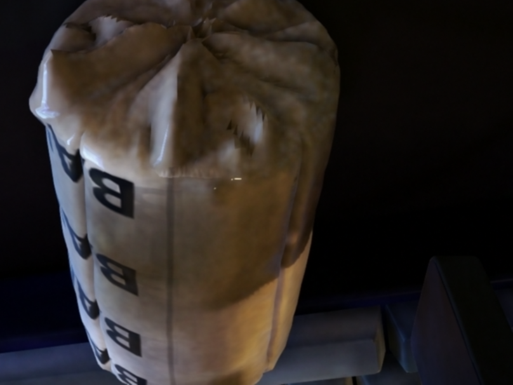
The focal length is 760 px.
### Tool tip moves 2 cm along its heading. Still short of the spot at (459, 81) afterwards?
yes

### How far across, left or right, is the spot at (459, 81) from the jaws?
Close to 56 mm right.

